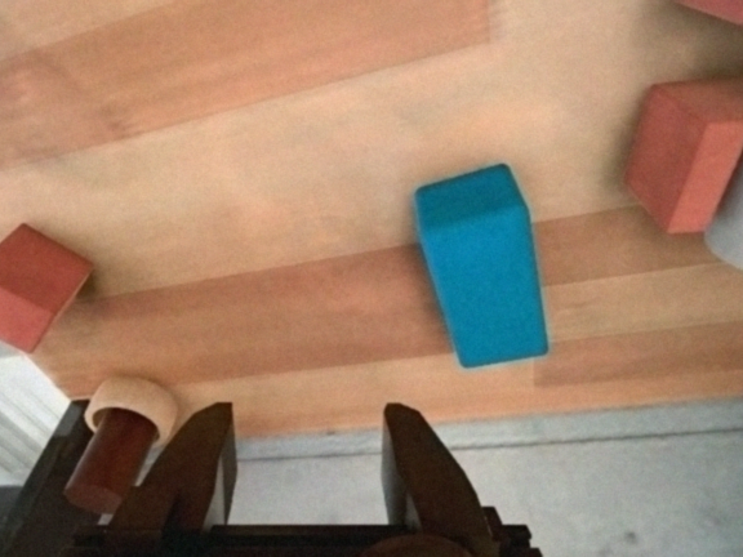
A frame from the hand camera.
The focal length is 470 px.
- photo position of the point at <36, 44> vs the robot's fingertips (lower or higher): Higher
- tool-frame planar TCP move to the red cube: Left 3.9 inches, up 1.7 inches
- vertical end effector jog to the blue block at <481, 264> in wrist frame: Up 2.1 inches
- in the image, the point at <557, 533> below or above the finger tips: Below
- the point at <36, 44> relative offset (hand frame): Left 3.1 inches, up 4.4 inches, forward 1.0 inches
